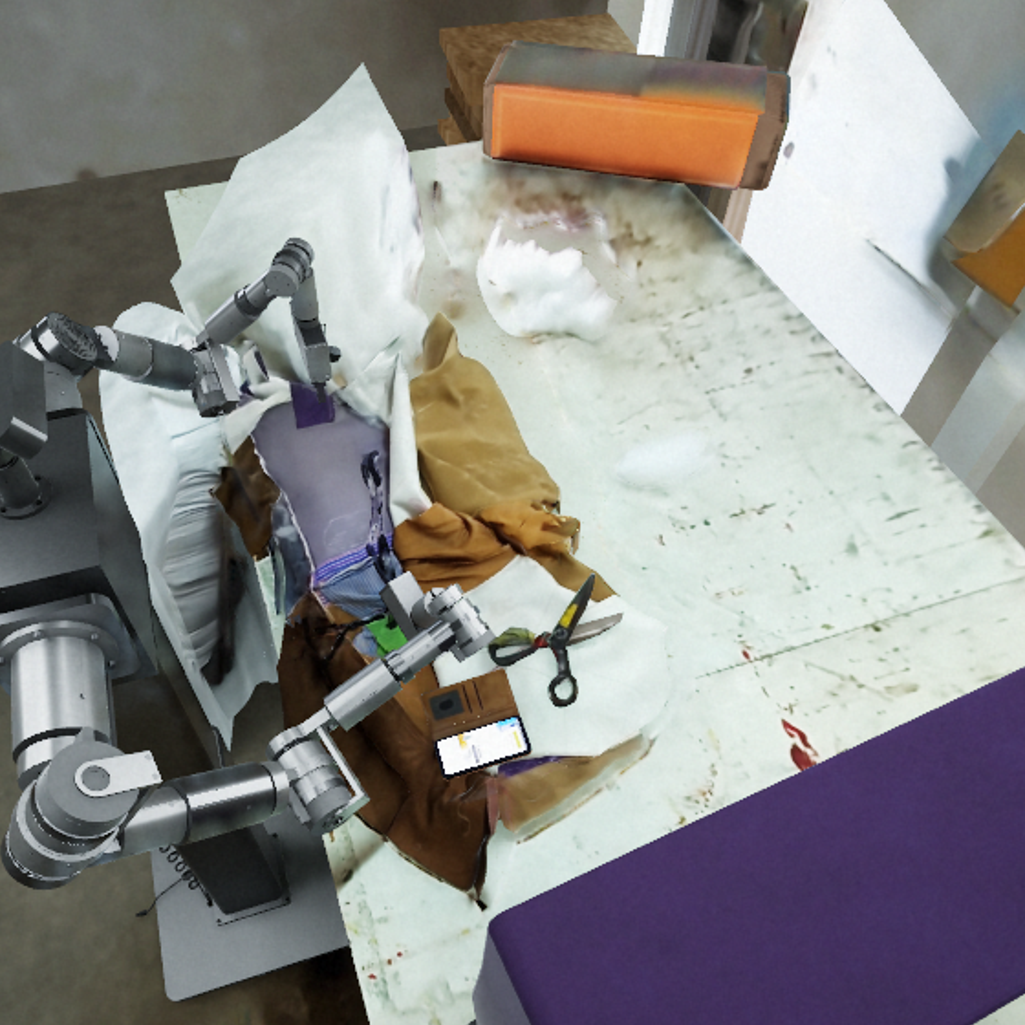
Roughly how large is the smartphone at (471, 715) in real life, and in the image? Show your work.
Physical size ≈ 16.8 cm
Edges: (461, 681), (488, 767)
Apparent size = √((488 − 461)² + (767 − 681)²) = 90 px
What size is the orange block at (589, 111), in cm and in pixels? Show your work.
Physical size ≈ 90.5 cm
Edges: (483, 100), (785, 132)
Apparent size = √((785 − 483)² + (132 − 100)²) = 304 px
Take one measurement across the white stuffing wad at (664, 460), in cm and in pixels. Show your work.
Physical size ≈ 21.7 cm
Edges: (616, 475), (704, 448)
Apparent size = √((704 − 616)² + (475 − 448)²) = 92 px
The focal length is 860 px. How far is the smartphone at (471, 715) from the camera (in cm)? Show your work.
Depth = focal length × physical size ÷ apparent size = 860 × 16.8 ÷ 90 = 160.5 cm
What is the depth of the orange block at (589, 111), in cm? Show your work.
Depth = focal length × physical size ÷ apparent size = 860 × 90.5 ÷ 304 = 256.0 cm
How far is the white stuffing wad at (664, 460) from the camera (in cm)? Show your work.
Depth = focal length × physical size ÷ apparent size = 860 × 21.7 ÷ 92 = 202.8 cm
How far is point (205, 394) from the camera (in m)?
1.661
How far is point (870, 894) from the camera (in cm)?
76.5
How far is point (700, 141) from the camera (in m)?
2.590
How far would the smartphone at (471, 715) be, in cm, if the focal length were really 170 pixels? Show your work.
Depth = focal length × physical size ÷ apparent size = 170 × 16.8 ÷ 90 = 31.7 cm
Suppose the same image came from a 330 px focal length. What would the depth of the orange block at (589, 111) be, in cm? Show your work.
Depth = focal length × physical size ÷ apparent size = 330 × 90.5 ÷ 304 = 98.2 cm
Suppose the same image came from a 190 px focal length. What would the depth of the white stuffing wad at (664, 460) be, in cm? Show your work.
Depth = focal length × physical size ÷ apparent size = 190 × 21.7 ÷ 92 = 44.8 cm
